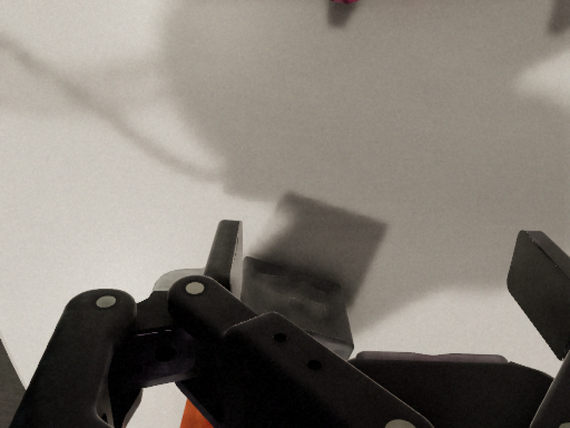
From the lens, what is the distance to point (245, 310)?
0.11m

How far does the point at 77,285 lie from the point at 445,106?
0.21 m

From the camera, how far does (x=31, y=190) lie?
0.25 m

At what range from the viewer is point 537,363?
29.9 centimetres

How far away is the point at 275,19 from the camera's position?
22.4 cm

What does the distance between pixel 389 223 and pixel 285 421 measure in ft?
0.62

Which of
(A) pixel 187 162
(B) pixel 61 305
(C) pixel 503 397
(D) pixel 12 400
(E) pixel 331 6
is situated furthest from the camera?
(D) pixel 12 400

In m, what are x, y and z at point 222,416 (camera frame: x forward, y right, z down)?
(0.111, -0.014, 0.044)

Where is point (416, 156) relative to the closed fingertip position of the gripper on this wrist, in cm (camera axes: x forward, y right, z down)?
(7.5, 3.5, -3.4)

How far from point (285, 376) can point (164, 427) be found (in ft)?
0.86

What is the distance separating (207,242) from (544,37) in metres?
0.18

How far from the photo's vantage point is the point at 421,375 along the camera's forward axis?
96 mm

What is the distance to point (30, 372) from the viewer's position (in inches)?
11.75

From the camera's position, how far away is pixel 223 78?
0.23 m

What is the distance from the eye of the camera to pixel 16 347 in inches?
11.47

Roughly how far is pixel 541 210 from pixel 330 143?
0.373 ft

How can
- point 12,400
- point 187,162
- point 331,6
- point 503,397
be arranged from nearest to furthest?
point 503,397 → point 331,6 → point 187,162 → point 12,400

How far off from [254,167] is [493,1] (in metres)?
0.13

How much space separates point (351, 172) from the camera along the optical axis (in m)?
0.25

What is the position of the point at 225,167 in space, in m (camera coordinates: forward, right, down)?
(0.251, -0.029, -0.022)

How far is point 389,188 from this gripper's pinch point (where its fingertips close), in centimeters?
8.7

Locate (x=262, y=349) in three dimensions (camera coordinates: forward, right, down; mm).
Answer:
(91, -4, 24)

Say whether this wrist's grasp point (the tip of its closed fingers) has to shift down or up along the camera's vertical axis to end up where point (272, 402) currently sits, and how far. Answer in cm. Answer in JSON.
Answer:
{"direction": "down", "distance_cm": 3.1}

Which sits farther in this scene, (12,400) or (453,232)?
(12,400)

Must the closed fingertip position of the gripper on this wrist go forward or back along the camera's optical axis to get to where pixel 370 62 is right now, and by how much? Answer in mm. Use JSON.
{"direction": "forward", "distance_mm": 58}

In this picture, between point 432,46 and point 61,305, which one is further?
point 61,305

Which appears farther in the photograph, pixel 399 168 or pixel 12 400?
pixel 12 400
